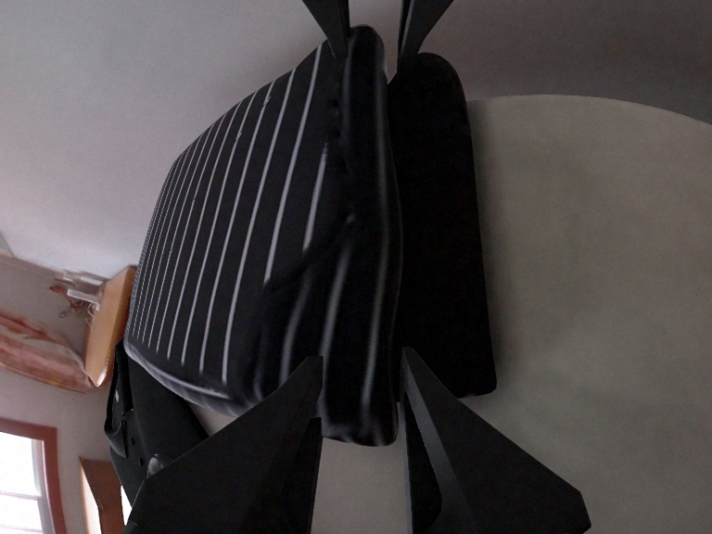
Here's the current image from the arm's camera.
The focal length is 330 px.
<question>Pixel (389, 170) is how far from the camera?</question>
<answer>118 mm</answer>
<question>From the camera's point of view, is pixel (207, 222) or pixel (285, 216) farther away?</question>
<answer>pixel (207, 222)</answer>
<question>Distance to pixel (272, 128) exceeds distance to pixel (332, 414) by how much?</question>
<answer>45 mm</answer>
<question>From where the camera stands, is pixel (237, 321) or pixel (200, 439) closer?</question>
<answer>pixel (237, 321)</answer>
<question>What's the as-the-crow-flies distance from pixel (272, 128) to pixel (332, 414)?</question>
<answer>123 mm</answer>
